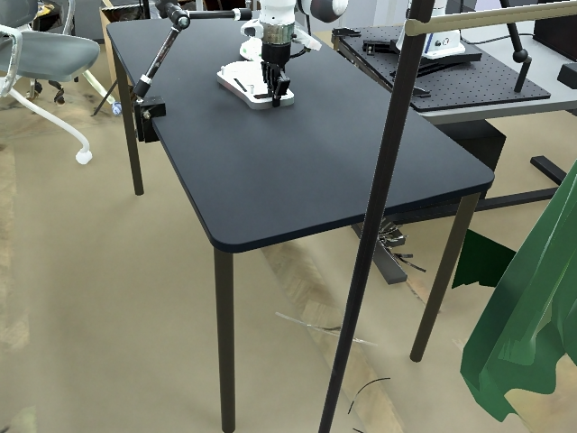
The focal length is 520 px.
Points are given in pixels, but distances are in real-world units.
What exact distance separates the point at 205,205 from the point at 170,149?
9.31 inches

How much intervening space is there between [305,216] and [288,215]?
3.3cm

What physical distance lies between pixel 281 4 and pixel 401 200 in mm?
541

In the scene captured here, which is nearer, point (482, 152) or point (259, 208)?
point (259, 208)

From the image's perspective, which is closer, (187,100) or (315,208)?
(315,208)

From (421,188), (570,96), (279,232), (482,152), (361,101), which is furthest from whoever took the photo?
(482,152)

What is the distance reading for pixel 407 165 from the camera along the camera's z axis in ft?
4.038

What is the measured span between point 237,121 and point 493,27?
1331mm

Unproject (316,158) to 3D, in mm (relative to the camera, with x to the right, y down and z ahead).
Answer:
(67, -137, 1234)

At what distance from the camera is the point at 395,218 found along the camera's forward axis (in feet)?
7.147

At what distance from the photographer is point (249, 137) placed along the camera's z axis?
50.89 inches

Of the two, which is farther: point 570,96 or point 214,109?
point 570,96

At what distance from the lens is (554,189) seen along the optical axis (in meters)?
2.422

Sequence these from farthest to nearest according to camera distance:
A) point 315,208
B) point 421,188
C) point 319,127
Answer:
1. point 319,127
2. point 421,188
3. point 315,208

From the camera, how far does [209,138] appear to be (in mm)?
1279

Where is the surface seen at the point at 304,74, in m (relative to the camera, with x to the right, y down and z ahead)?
(0.049, -0.440, 1.616)

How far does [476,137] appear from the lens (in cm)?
211.3

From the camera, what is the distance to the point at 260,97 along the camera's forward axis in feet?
4.743

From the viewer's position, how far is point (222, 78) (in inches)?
59.42

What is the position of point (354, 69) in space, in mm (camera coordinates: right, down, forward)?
(212, -472, 1672)

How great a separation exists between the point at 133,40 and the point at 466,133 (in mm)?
1331

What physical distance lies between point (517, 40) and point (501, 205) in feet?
3.544

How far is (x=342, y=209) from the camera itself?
108.1 centimetres
